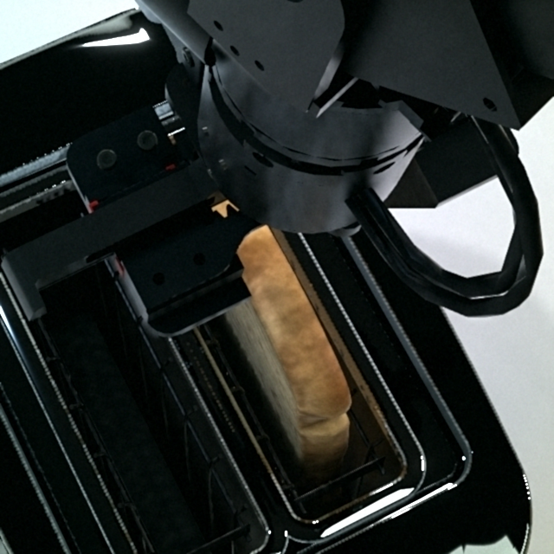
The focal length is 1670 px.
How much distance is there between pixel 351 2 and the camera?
0.903 ft

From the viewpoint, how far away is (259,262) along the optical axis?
562 millimetres

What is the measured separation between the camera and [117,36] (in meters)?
0.638

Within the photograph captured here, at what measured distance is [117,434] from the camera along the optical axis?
690mm

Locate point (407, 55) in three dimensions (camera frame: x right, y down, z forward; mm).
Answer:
(22, -38, 284)

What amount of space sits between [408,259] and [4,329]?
0.782 feet

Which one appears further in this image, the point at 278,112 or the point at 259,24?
the point at 278,112

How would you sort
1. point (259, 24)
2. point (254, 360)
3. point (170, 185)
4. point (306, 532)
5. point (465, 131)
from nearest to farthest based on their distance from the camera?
1. point (259, 24)
2. point (170, 185)
3. point (465, 131)
4. point (306, 532)
5. point (254, 360)

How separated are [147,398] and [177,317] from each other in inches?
9.53

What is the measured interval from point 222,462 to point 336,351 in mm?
58

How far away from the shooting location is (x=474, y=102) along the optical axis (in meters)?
0.279

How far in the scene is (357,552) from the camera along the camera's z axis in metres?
0.561

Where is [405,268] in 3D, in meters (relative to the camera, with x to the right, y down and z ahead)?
(0.031, -0.002, 0.396)

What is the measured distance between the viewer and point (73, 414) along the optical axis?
0.719 meters

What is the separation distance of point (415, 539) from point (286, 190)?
0.202 m

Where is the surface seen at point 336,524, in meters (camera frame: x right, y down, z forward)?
(0.020, 0.084, 0.570)

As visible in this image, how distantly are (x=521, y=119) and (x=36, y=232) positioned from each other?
0.390 meters

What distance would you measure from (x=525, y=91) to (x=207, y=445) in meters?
0.374

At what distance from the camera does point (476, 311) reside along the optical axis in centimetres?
37.6

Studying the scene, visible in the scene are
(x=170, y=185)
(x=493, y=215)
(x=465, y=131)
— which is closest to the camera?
(x=170, y=185)

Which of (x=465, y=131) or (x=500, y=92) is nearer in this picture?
(x=500, y=92)

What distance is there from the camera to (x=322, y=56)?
11.52 inches
